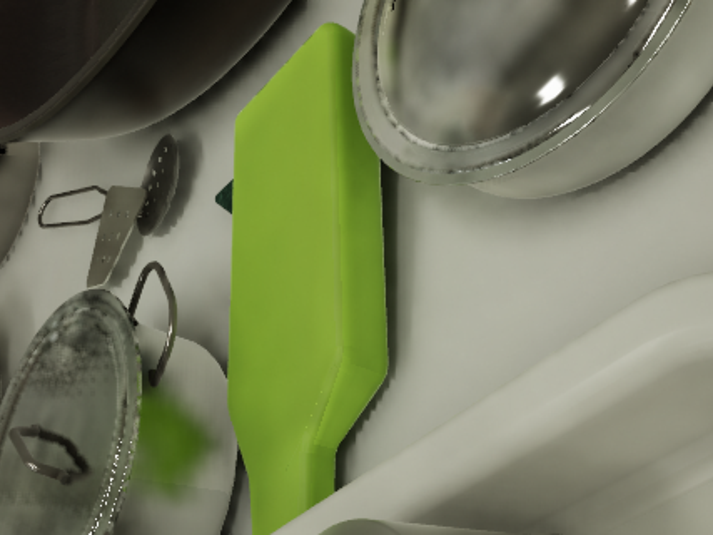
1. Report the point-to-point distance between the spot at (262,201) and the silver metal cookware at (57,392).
Roughly 89 millimetres
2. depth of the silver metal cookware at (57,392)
Roughly 284 millimetres
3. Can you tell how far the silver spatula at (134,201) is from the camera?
Roughly 363 millimetres
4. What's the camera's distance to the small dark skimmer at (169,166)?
Roughly 360 millimetres
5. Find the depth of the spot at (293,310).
Roughly 240 millimetres
